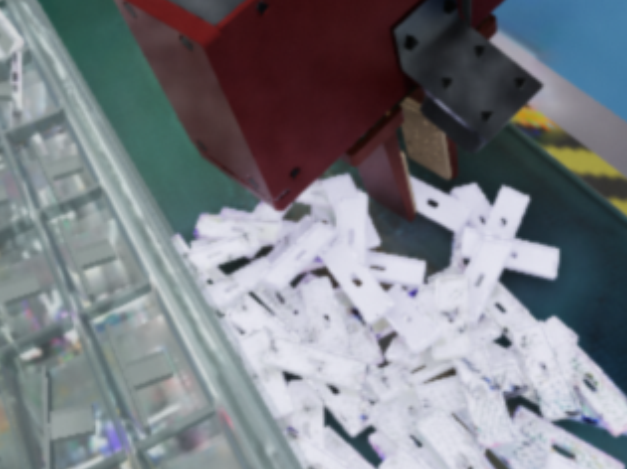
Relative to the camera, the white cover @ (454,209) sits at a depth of 33 centimeters.
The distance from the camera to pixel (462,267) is 32 centimeters.
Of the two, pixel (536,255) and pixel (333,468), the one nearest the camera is pixel (333,468).
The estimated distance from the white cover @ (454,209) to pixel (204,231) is 10 centimeters.
